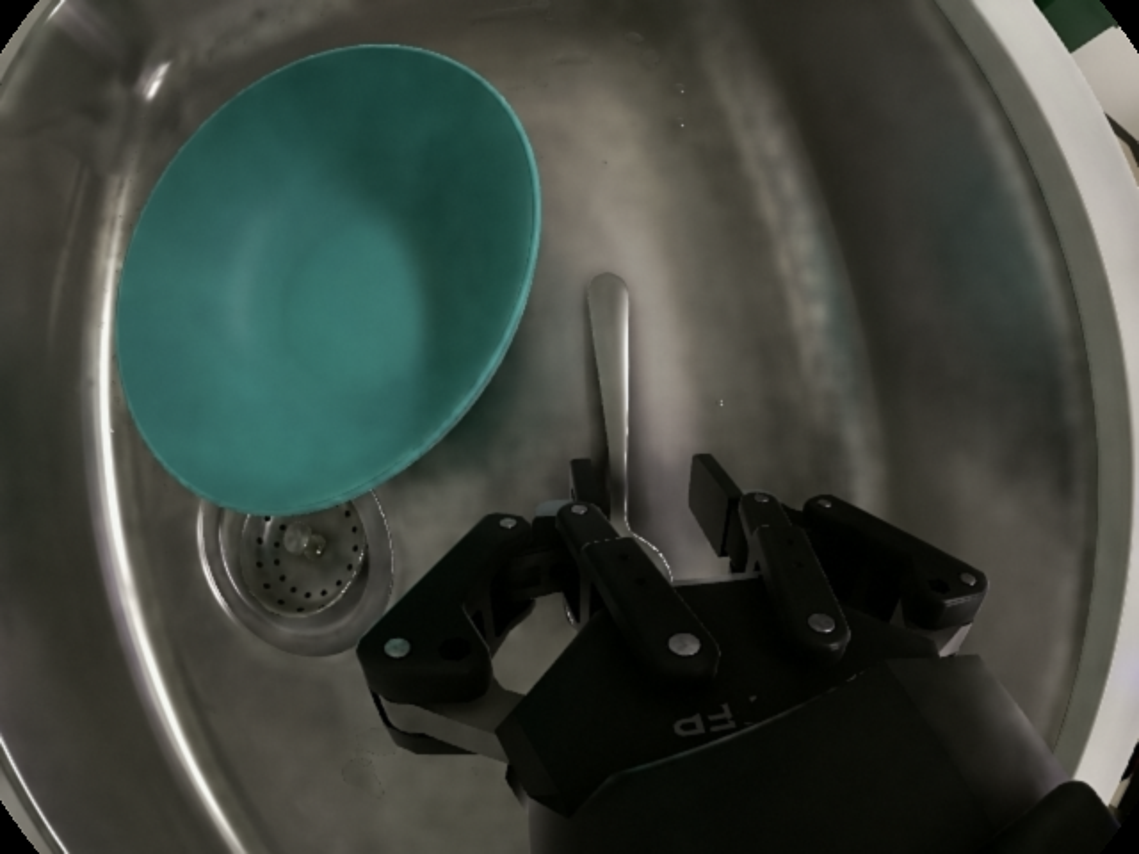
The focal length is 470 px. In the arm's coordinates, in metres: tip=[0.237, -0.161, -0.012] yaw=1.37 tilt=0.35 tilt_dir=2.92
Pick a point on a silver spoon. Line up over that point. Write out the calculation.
Silver spoon: pixel (614, 330)
Going straight down, the gripper lands at: (628, 475)
Gap right in the image ≈ -0.005 m
Gap up in the image ≈ 0.060 m
Image right, in the arm's axes = (cos(yaw), sin(yaw)) = (cos(1.37), sin(1.37)) = (0.199, 0.980)
Image up, in the arm's axes = (-sin(yaw), cos(yaw)) = (-0.980, 0.199)
Move = gap right × image right + gap up × image up = -0.005 × (0.199, 0.980) + 0.060 × (-0.980, 0.199) = (-0.060, 0.007) m
Goal = tip + move = (0.237, -0.161) + (-0.060, 0.007) = (0.177, -0.154) m
Length of the move = √((-0.060)² + 0.007²) = 0.060 m
Lined up before moving (within 0.02 m)? 0.060 ≥ 0.02, so no
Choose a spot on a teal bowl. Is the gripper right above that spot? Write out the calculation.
Teal bowl: pixel (360, 203)
Going straight down, the gripper lands at: (628, 475)
Gap right in the image ≈ -0.118 m
Gap up in the image ≈ 0.125 m
Image right, in the arm's axes = (cos(yaw), sin(yaw)) = (cos(1.37), sin(1.37)) = (0.199, 0.980)
Image up, in the arm's axes = (-sin(yaw), cos(yaw)) = (-0.980, 0.199)
Move = gap right × image right + gap up × image up = -0.118 × (0.199, 0.980) + 0.125 × (-0.980, 0.199) = (-0.146, -0.091) m
Goal = tip + move = (0.237, -0.161) + (-0.146, -0.091) = (0.091, -0.252) m
Length of the move = √((-0.146)² + (-0.091)²) = 0.172 m
Lined up (within 0.02 m)? 0.172 ≥ 0.02, so no
